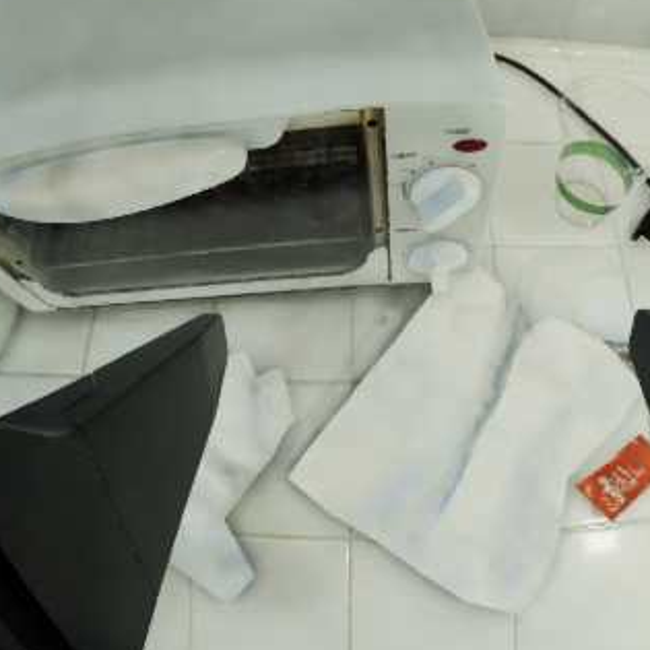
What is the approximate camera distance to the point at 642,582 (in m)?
0.313

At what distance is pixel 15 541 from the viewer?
0.169 ft

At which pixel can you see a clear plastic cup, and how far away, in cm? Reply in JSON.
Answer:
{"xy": [605, 166], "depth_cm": 32.3}

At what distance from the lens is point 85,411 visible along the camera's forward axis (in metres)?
0.069

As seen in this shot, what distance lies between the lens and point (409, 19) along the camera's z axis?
0.256 metres

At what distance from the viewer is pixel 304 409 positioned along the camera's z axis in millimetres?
394

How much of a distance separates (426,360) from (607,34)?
417mm

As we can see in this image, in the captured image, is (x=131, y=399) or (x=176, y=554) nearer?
(x=131, y=399)

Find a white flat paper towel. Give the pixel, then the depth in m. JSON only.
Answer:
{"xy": [419, 459], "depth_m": 0.360}

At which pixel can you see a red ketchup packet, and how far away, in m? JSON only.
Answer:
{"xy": [626, 473], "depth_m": 0.339}

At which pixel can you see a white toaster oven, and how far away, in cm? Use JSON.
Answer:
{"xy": [58, 145], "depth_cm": 25.2}

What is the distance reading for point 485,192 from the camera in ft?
0.956

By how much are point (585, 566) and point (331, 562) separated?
0.574ft

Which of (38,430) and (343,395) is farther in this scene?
(343,395)

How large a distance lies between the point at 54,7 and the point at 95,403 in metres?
0.369

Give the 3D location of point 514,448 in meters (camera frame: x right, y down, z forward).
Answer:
(0.128, 0.085, 0.354)

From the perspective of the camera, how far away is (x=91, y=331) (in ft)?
1.445

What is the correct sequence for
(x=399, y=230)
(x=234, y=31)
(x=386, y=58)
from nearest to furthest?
(x=386, y=58) → (x=234, y=31) → (x=399, y=230)

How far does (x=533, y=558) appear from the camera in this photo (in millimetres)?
325

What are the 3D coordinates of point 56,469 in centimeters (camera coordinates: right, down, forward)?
(-3.2, 1.7, 6.0)

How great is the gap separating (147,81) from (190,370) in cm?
22.6
